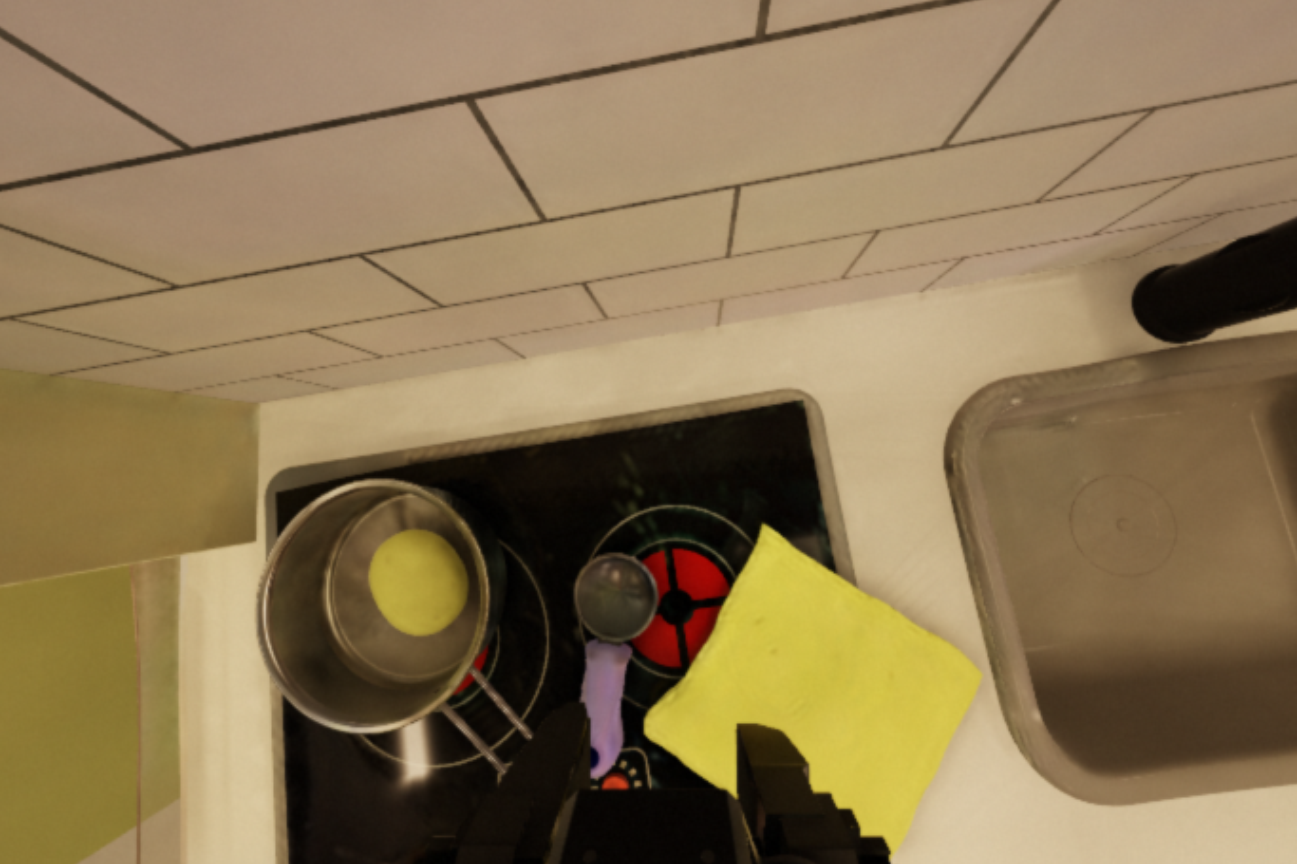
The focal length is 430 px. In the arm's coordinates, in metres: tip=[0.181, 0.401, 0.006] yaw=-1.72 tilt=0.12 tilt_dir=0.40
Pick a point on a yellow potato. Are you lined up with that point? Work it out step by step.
Yellow potato: pixel (407, 570)
Where the gripper would land: (674, 649)
Gap right in the image ≈ -0.104 m
Gap up in the image ≈ 0.042 m
Image right, in the arm's axes = (cos(yaw), sin(yaw)) = (cos(-1.72), sin(-1.72)) = (-0.149, -0.989)
Image up, in the arm's axes = (-sin(yaw), cos(yaw)) = (0.989, -0.149)
Move = gap right × image right + gap up × image up = -0.104 × (-0.149, -0.989) + 0.042 × (0.989, -0.149) = (0.057, 0.097) m
New position = tip + move = (0.181, 0.401) + (0.057, 0.097) = (0.238, 0.498) m
Length of the move = √(0.057² + 0.097²) = 0.113 m
Lined up (within 0.02 m)? 0.113 ≥ 0.02, so no
